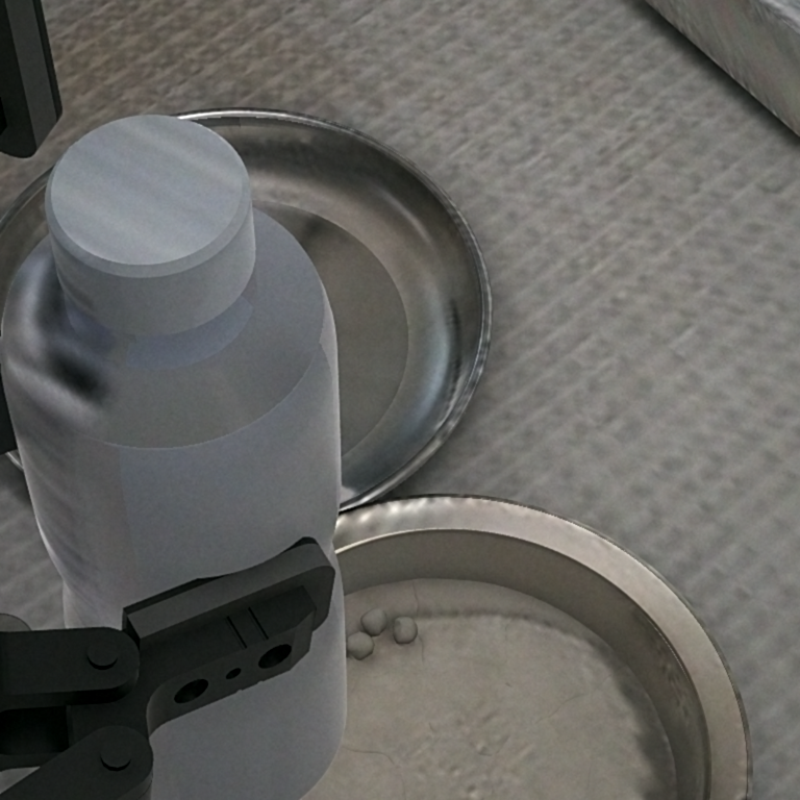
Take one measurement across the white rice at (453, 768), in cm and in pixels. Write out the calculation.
Actual span ≈ 2.2 cm
Edges: (399, 768), (492, 768)
Span in the image = 492 - 399 = 93 px
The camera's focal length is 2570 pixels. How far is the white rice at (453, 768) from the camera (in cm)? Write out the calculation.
Distance = focal length · actual span / span in the image = 2570 · 2.2 / 93 = 60.8 cm
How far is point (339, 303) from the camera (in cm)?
70.0
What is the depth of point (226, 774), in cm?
49.9
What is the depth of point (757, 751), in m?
0.626
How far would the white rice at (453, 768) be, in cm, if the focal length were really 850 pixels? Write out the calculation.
Distance = focal length · actual span / span in the image = 850 · 2.2 / 93 = 20.1 cm
